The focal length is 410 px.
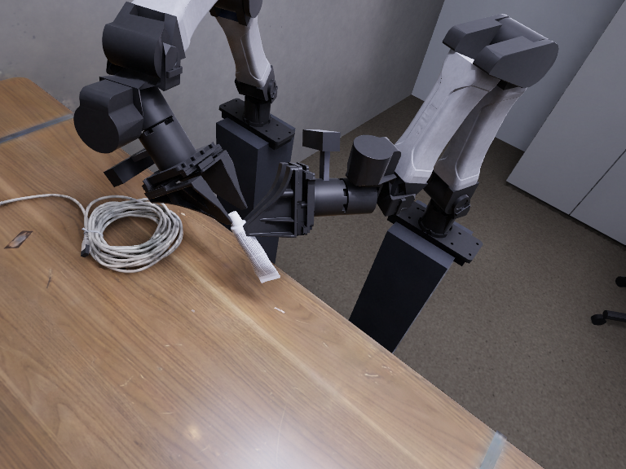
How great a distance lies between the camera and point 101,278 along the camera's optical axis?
65.5 cm

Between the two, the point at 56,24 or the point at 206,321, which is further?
the point at 56,24

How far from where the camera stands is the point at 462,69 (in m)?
0.530

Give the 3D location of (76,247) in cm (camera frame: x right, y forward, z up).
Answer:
(-39.9, 68.7, -2.3)

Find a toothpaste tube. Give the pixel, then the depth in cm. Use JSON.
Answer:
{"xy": [257, 257], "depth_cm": 59.8}

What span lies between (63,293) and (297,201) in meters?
0.390

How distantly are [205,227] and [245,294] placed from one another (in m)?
0.167

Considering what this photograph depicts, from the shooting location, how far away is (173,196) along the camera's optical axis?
56.0 cm

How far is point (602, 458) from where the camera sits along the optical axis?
148.2 centimetres

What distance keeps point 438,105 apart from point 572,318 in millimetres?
1794

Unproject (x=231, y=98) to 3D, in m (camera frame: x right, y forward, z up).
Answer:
(-0.324, 1.628, 0.545)

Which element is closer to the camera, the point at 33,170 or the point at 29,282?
the point at 29,282

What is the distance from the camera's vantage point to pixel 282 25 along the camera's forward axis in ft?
5.331

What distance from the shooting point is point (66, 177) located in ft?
2.604

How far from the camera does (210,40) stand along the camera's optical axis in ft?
4.559

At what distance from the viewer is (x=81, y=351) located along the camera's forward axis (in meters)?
0.572

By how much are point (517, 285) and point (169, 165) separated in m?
1.906

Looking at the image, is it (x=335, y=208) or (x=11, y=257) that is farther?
(x=11, y=257)
